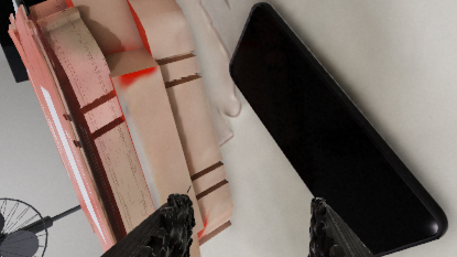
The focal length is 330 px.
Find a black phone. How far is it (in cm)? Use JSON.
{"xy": [363, 162], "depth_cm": 17.8}
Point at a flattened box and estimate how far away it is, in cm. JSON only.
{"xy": [102, 217], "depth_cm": 25.2}
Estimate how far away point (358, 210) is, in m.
0.193
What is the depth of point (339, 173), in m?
0.196
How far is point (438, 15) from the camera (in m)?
0.132
